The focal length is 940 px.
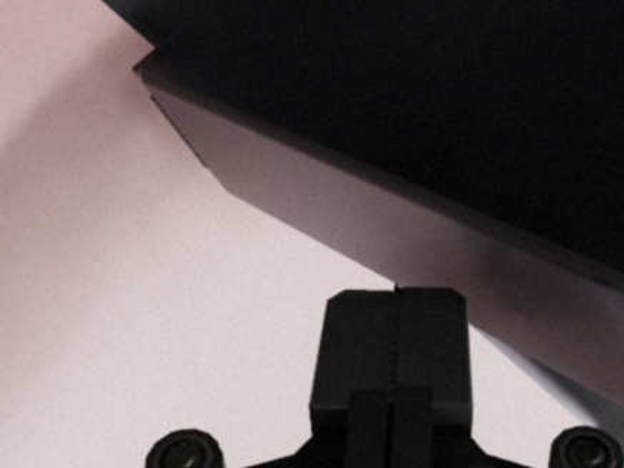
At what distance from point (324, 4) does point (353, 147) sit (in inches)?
1.50

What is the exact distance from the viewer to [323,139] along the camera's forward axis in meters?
0.122

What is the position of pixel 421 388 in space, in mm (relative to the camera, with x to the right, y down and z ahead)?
(12, 16, 99)

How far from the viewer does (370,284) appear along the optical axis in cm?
22.5

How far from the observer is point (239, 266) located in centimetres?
20.4

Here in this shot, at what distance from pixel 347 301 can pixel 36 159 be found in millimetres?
88

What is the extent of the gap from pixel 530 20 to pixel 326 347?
5.0 cm

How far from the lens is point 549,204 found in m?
0.095

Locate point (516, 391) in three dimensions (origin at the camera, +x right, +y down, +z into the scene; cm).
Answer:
(5.7, 4.4, 26.2)

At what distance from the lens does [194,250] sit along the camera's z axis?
0.648 feet

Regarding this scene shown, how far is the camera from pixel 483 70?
11.6cm

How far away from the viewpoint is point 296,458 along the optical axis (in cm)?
9.9

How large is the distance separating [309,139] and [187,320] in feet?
0.281

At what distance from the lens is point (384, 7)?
5.41 inches

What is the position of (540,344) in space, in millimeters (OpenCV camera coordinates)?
(28, 13, 112)

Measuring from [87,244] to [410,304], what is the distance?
0.307 feet

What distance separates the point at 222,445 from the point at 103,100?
7.9cm

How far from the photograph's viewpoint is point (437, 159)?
0.109 metres
